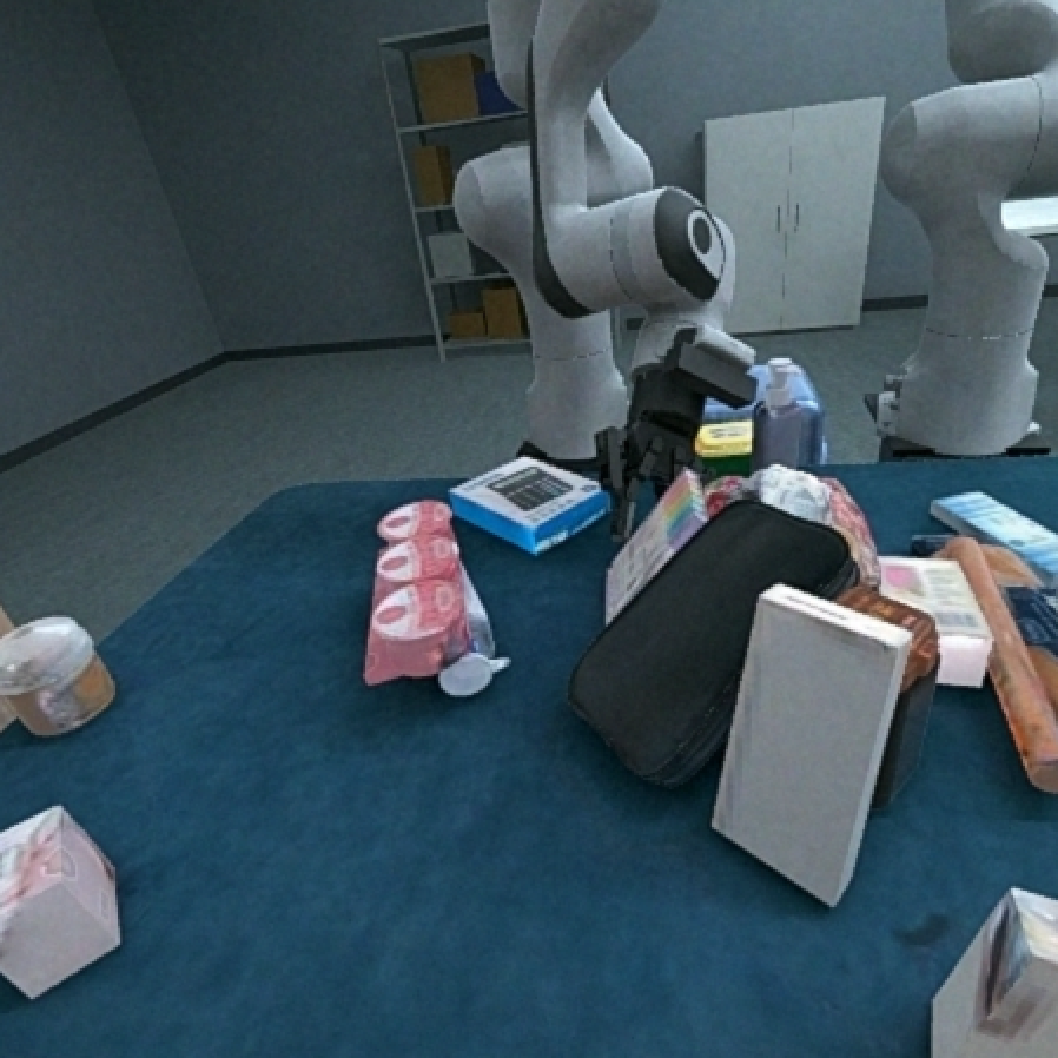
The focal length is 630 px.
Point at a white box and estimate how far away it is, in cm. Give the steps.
Position in the image: (792, 672)
Edge pixels: (772, 866), (838, 605)
Apparent size = √((838 − 772)² + (866 − 605)²) = 269 px
Physical size ≈ 15.5 cm
Depth = focal length × physical size / apparent size = 630 × 15.5 / 269 = 36.3 cm
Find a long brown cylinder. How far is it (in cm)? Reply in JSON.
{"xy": [1052, 774], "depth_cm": 36.8}
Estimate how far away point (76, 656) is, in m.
0.525
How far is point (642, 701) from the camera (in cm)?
42.3
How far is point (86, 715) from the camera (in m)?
0.538
